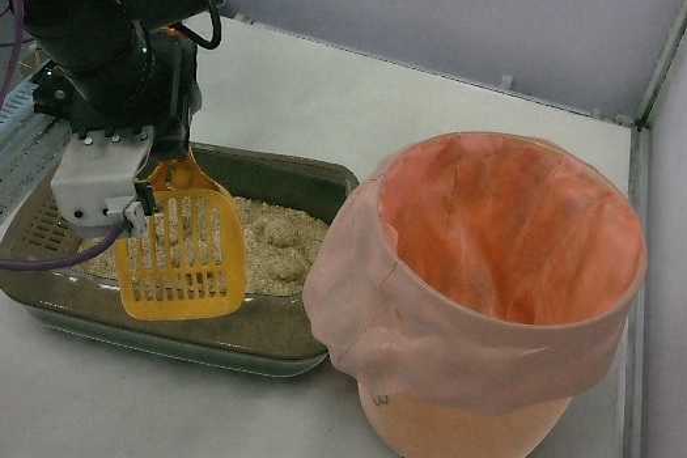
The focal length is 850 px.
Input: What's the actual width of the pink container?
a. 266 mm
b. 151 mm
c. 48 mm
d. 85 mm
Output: a.
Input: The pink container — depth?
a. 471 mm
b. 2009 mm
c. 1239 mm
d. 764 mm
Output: d.
